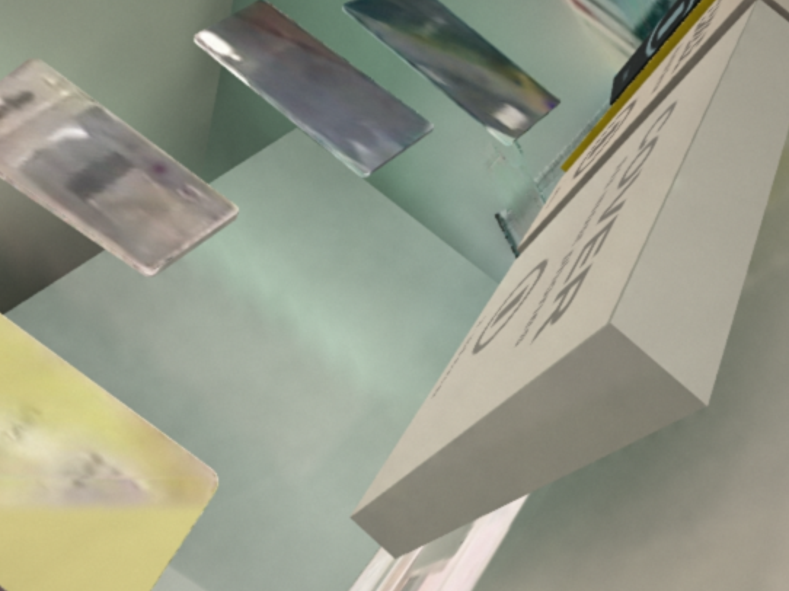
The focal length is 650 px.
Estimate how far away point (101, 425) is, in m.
0.272
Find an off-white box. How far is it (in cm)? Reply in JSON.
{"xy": [596, 306], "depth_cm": 16.2}
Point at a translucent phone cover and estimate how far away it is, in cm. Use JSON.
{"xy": [147, 203], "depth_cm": 33.3}
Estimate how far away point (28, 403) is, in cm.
26.6
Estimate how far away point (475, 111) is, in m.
0.464
